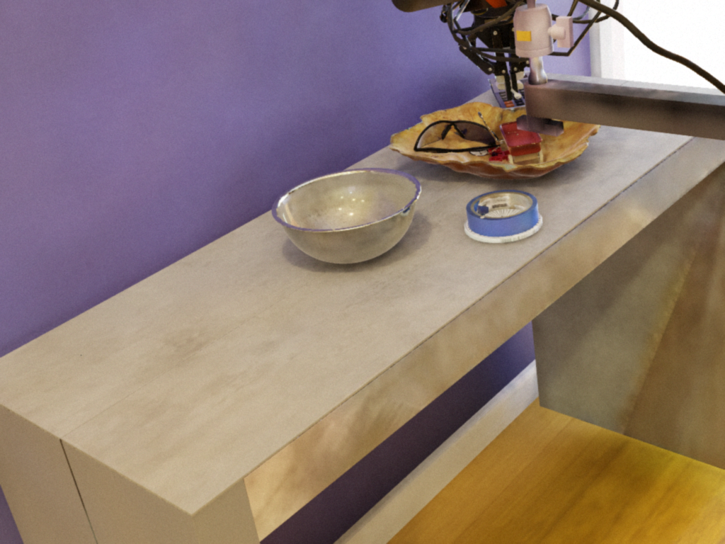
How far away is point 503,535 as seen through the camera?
1.931 m

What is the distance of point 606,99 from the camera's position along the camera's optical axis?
71.0 cm

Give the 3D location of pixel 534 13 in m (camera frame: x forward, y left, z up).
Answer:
(0.722, -0.121, 0.182)

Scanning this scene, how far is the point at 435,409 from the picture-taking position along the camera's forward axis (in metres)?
2.032

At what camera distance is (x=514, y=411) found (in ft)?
7.345

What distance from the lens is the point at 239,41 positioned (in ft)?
4.781

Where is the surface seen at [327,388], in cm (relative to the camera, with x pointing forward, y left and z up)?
(109.0, 3.7, -12.4)

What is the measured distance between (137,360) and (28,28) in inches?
16.18

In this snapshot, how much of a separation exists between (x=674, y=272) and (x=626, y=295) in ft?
0.411

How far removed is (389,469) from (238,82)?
840 millimetres

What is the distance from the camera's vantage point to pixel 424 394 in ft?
3.850

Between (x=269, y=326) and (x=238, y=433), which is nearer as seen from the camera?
(x=238, y=433)

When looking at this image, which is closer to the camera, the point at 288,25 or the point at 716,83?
the point at 716,83

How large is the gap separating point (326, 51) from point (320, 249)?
0.436m

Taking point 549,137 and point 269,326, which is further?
point 549,137

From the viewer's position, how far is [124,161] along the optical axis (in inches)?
53.07

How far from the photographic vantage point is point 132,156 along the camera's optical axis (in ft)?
4.449
